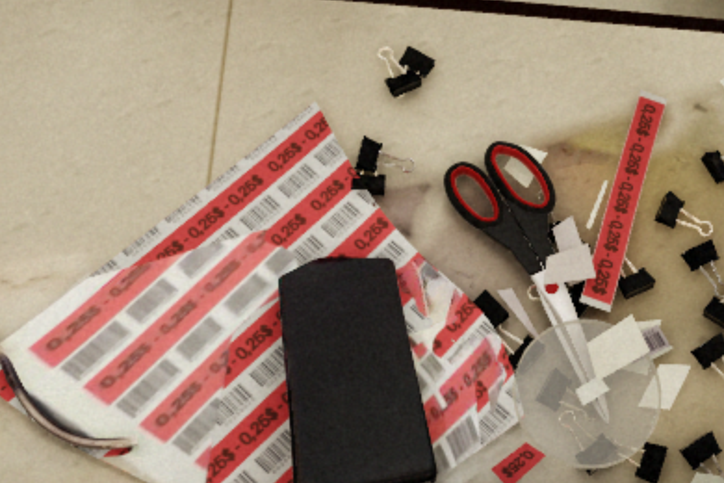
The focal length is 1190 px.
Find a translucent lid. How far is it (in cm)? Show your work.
Pixel: (598, 424)
Endpoints: (586, 319), (586, 468)
Apparent size = 468 − 319 = 149 px
Physical size ≈ 10.2 cm
Depth = focal length × physical size ÷ apparent size = 1190 × 10.2 ÷ 149 = 81.5 cm
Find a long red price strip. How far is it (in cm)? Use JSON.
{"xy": [632, 158], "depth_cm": 93.8}
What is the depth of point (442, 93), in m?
0.942
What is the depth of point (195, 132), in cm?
88.8
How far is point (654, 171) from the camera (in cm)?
93.8
